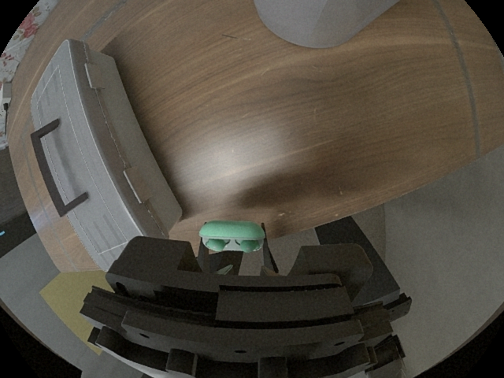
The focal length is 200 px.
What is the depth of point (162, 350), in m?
0.03
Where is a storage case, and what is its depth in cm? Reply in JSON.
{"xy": [118, 167], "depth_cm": 17.1}
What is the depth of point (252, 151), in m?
0.24
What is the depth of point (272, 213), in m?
0.26
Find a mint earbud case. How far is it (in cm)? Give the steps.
Position in the image: (242, 232)
Edge pixels: (199, 234), (265, 237)
Span in the image = sqrt((265 - 199)^2 + (237 - 234)^2) = 66 px
Actual span: about 5.7 cm
Distance = focal length * actual span / span in the image = 200 * 5.7 / 66 = 17.3 cm
